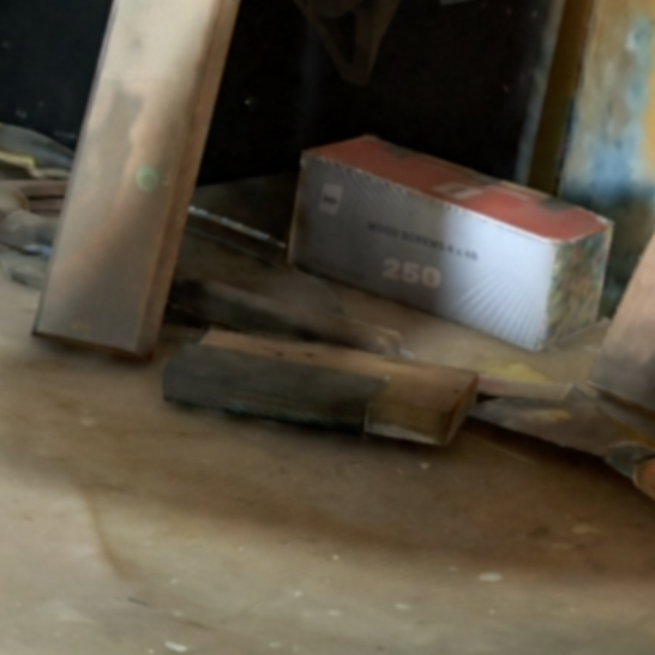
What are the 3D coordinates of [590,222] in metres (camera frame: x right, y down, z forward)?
(0.152, -0.061, 2.133)

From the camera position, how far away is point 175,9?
2.079m

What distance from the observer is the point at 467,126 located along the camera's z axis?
2224mm

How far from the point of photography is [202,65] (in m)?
2.069

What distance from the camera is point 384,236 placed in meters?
2.160

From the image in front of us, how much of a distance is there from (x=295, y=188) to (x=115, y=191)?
0.212 metres

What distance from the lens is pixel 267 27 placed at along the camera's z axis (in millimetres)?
2241

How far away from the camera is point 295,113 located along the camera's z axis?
2.250 meters

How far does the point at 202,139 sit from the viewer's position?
2.076 meters

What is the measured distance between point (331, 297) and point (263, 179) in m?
0.130

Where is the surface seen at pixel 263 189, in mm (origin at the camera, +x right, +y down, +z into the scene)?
(-39, -84, 2250)

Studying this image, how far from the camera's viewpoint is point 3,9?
7.461 ft
